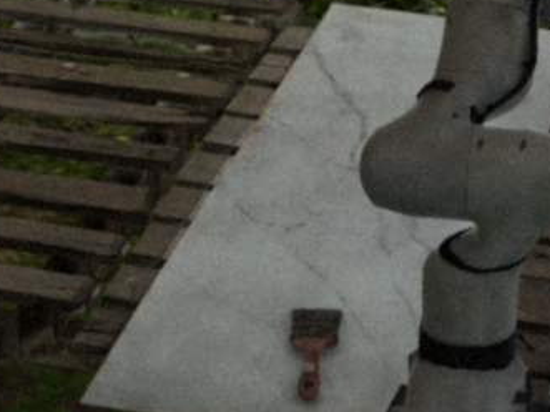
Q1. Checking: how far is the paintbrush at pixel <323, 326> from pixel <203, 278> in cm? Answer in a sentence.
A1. The actual distance between the paintbrush at pixel <323, 326> and pixel <203, 278> is close to 22 cm.

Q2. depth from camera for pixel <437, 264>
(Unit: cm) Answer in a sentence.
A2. The distance from the camera to pixel <437, 264> is 364 cm.

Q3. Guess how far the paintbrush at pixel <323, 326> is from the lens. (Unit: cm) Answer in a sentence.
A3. In camera coordinates, the paintbrush at pixel <323, 326> has a depth of 425 cm.

